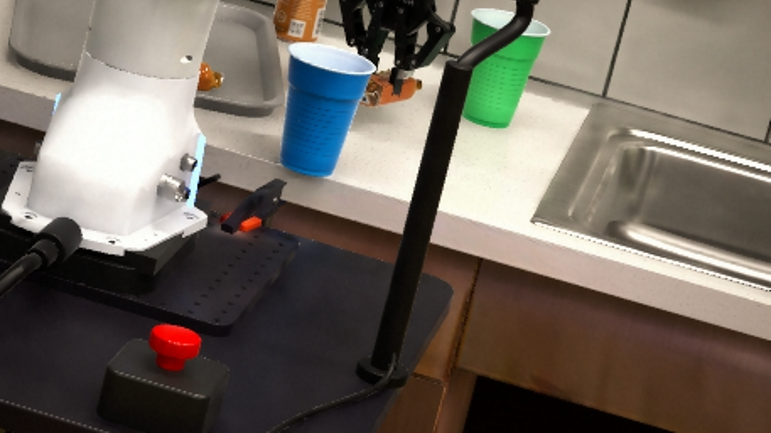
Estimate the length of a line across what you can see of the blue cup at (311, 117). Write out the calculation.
Real span ≈ 14.1 cm
Endpoints: (293, 171), (335, 47)
Span in the image = √((335 − 293)² + (171 − 47)²) = 131 px
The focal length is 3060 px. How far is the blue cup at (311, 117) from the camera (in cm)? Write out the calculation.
Depth = focal length × real span / span in the image = 3060 × 14.1 / 131 = 329.4 cm
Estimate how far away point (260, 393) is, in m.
2.62
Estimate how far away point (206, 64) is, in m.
3.33
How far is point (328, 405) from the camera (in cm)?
261.8
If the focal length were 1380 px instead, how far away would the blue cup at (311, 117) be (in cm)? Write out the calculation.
Depth = focal length × real span / span in the image = 1380 × 14.1 / 131 = 148.5 cm
